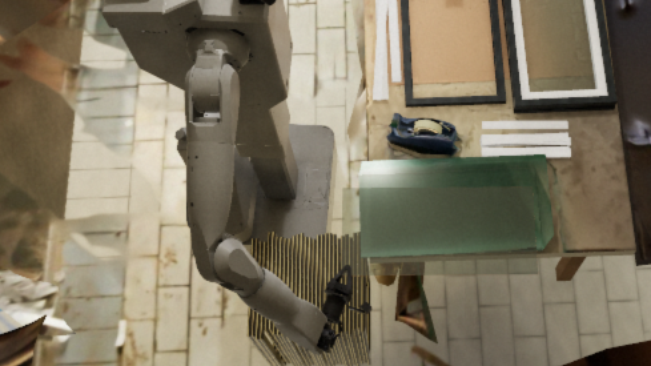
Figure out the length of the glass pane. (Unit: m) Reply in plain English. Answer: The real-world length of the glass pane comes to approximately 0.56 m.
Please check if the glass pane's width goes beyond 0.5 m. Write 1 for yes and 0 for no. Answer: 0
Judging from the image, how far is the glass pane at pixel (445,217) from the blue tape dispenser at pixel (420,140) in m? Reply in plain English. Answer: The distance from the glass pane at pixel (445,217) to the blue tape dispenser at pixel (420,140) is 0.26 m.
